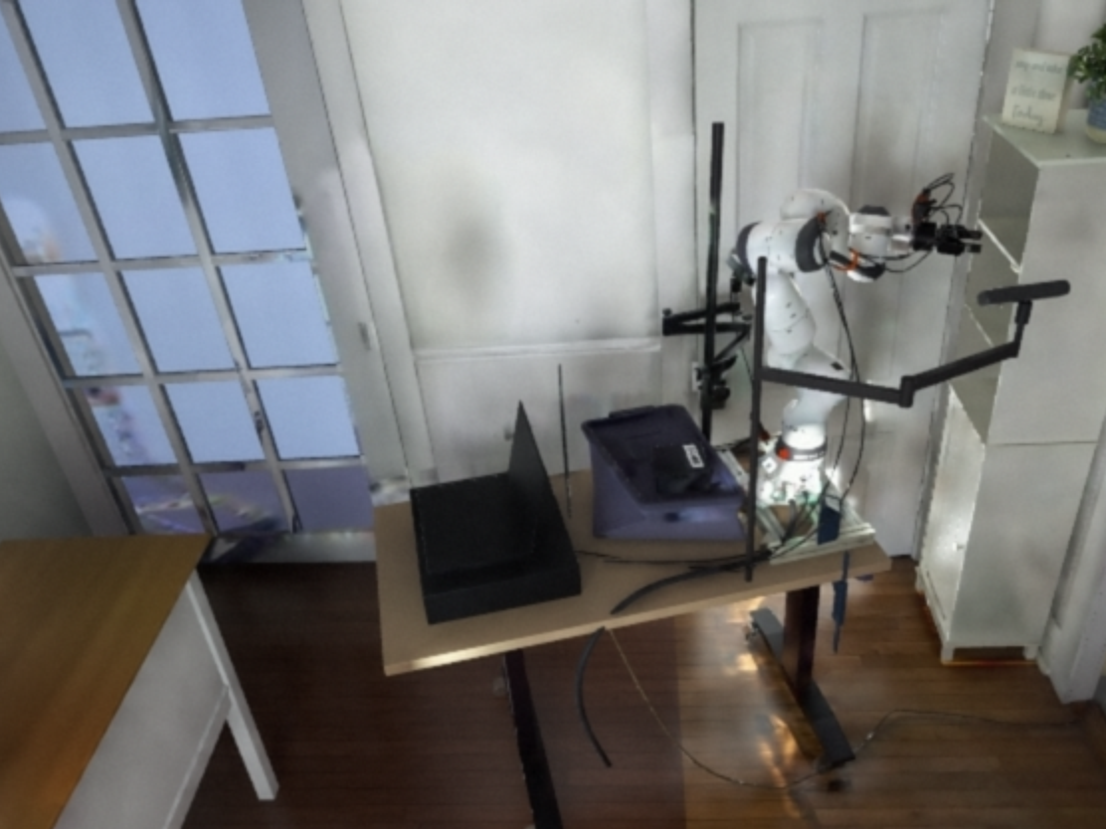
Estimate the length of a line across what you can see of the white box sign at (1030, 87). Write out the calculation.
Real span ≈ 15.3 cm
Edge pixels: (1006, 83), (1069, 95)
Span in pixels = √((1069 − 1006)² + (95 − 83)²) = 64 px
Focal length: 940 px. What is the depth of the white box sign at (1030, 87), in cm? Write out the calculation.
Distance = focal length × real span ÷ span in pixels = 940 × 15.3 ÷ 64 = 224.7 cm
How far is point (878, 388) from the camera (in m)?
1.802
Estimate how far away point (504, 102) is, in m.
2.596
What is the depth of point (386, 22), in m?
2.491
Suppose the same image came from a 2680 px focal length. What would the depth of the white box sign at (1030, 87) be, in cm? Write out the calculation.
Distance = focal length × real span ÷ span in pixels = 2680 × 15.3 ÷ 64 = 640.7 cm
